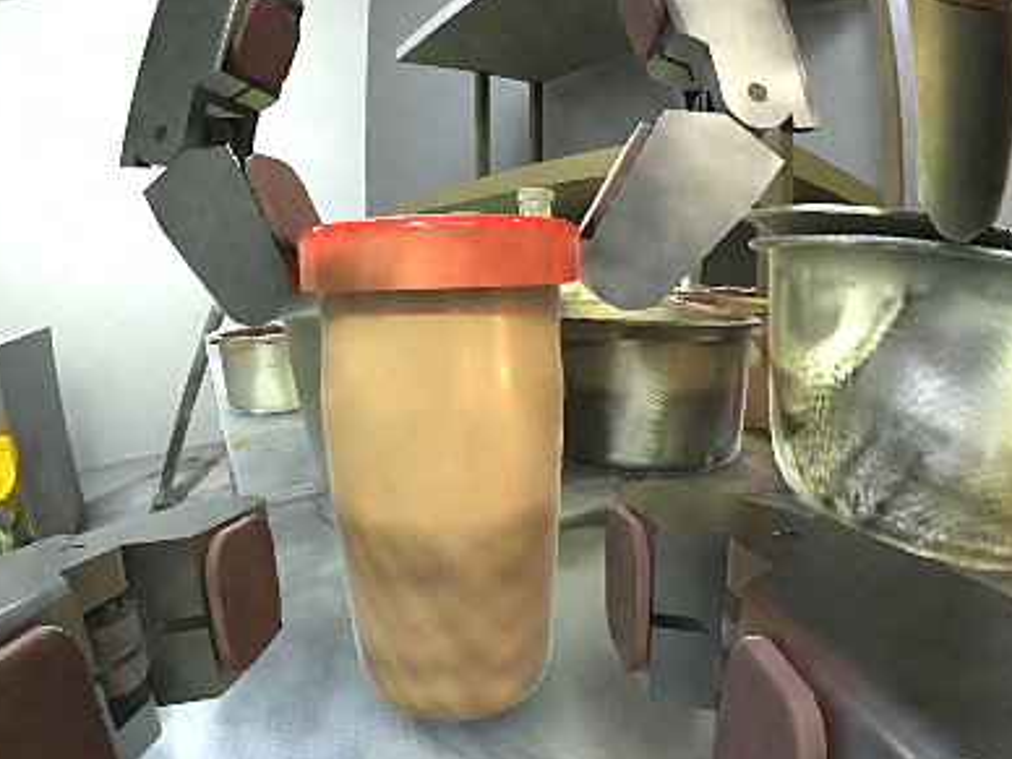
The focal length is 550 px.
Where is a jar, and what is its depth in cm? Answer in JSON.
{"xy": [476, 418], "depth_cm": 11.0}
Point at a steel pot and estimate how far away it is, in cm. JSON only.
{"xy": [937, 353], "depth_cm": 17.8}
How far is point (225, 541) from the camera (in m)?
0.096
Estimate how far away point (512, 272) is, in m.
0.100
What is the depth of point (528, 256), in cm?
10.1
